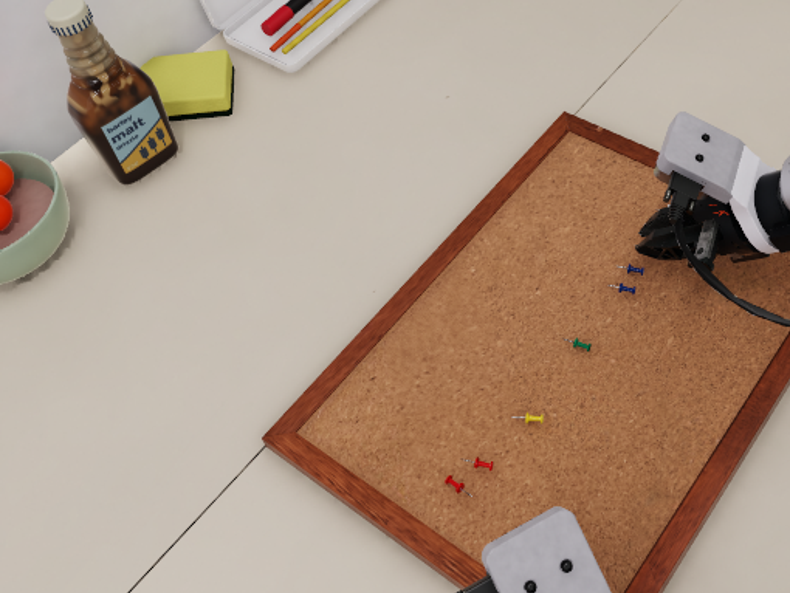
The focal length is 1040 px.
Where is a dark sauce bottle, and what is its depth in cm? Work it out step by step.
Pixel: (110, 95)
Opposite edges: (74, 123), (148, 74)
Apparent size = √((148 - 74)² + (123 - 74)²) = 89 px
Actual size ≈ 7.7 cm
Depth = focal length · actual size / apparent size = 1040 · 7.7 / 89 = 90.0 cm
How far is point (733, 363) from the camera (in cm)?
77.3
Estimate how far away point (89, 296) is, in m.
0.898
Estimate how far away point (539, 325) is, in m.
0.814
